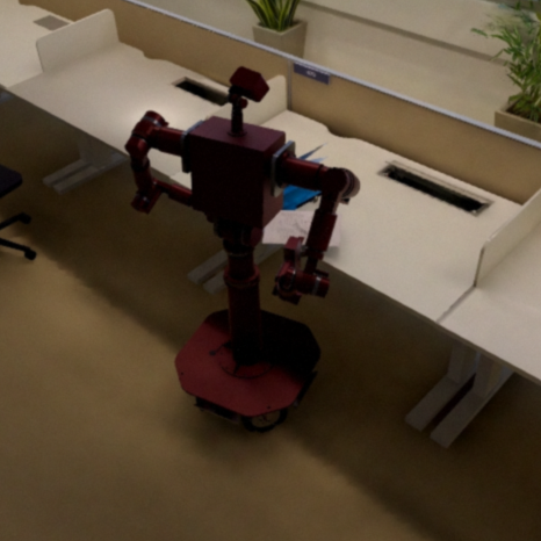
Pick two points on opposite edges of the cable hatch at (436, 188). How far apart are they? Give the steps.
True span ≈ 49.2 cm
Edges: (384, 167), (486, 209)
Apparent span = √((486 − 384)² + (209 − 167)²) = 110 px
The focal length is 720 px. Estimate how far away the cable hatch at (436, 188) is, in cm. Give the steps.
Depth = focal length × true span / apparent span = 720 × 49.2 / 110 = 322.0 cm
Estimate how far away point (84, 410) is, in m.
3.214
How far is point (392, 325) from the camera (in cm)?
350.4
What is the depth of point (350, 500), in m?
2.807
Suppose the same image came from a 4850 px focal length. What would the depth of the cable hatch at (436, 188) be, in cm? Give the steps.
Depth = focal length × true span / apparent span = 4850 × 49.2 / 110 = 2169.3 cm
